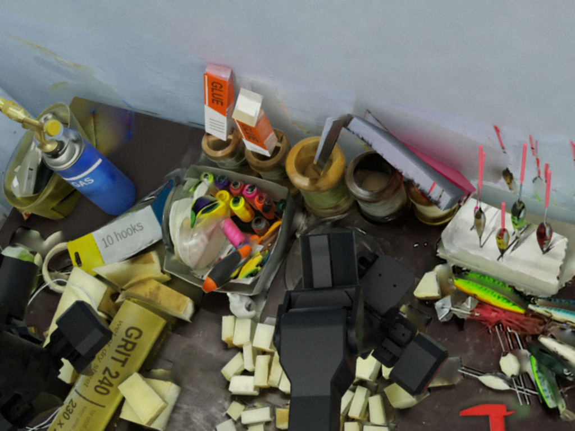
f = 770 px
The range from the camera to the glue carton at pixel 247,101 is 1.002 m.
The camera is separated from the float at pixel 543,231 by 0.892 m.
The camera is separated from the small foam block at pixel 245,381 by 1.039 m.
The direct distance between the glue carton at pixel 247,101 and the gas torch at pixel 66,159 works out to 0.278 m.
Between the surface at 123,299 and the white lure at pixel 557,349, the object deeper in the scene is the surface at 123,299.
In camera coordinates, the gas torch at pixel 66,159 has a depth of 1.078 m.
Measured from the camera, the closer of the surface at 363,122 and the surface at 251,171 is the surface at 363,122.
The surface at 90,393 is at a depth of 1.051 m.
